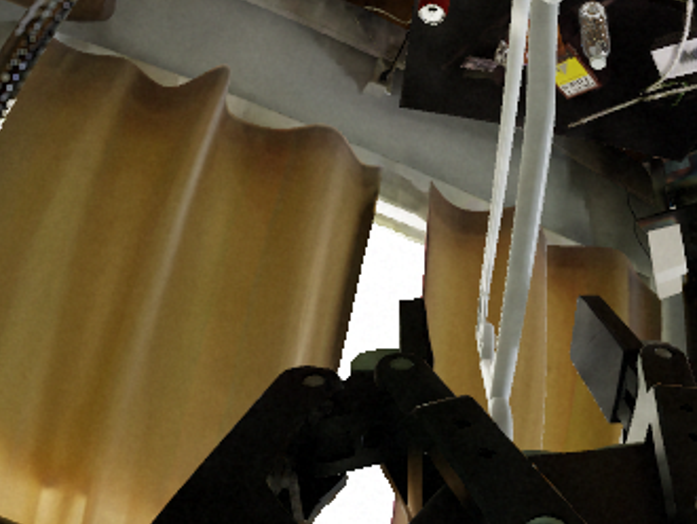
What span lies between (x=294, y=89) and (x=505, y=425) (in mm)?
1620

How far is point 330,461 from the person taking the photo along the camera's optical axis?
11.6 centimetres

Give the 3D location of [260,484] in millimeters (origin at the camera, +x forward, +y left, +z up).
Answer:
(86, 14, -35)

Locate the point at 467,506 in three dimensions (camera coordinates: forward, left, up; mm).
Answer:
(78, -17, -36)

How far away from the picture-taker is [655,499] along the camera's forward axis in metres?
0.077

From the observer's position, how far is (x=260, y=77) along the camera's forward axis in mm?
1628

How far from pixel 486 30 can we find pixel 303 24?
0.673 meters

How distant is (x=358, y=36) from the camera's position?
5.955 feet

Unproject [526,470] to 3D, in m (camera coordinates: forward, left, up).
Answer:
(0.079, -0.026, -0.031)

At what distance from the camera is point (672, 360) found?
115mm

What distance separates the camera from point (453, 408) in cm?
9.7

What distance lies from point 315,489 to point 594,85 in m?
1.519

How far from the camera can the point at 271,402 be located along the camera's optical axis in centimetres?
10.9

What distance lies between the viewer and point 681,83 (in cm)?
131.6

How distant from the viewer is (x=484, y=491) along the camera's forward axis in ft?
0.250
